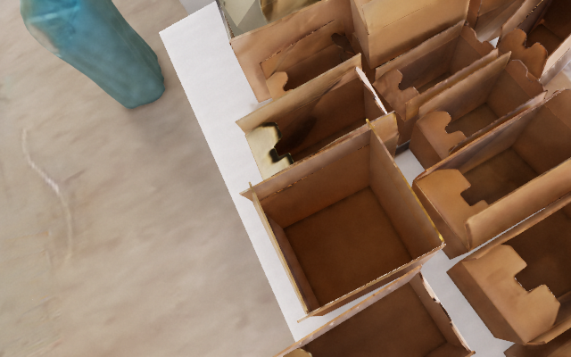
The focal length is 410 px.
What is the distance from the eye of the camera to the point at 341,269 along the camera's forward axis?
767mm

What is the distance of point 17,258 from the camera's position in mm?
1643

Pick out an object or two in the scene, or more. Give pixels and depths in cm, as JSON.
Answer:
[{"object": "teal cylinder", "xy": [116, 50], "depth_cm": 142.0}, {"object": "carton", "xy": [338, 236], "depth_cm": 78.6}]

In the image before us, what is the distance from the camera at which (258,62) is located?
0.78m

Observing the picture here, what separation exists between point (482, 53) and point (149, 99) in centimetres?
134.8

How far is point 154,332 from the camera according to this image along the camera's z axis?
144.2cm

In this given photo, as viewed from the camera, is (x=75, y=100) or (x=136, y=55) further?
(x=75, y=100)

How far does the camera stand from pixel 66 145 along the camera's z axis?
5.759ft

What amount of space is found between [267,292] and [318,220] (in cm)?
68.3

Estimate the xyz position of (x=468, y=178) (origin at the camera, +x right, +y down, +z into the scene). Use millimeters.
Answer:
(339, 1, 768)

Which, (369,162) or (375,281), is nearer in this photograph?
(375,281)

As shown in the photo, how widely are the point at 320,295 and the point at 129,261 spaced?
1.01 meters

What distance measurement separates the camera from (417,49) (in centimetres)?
69.5

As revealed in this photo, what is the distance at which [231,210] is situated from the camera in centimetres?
151.4

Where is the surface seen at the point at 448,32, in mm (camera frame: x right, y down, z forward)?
(272, -244, 694)

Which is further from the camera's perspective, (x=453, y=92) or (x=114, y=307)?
(x=114, y=307)

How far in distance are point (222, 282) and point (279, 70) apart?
2.934 feet

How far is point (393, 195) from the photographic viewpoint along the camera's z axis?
25.31 inches
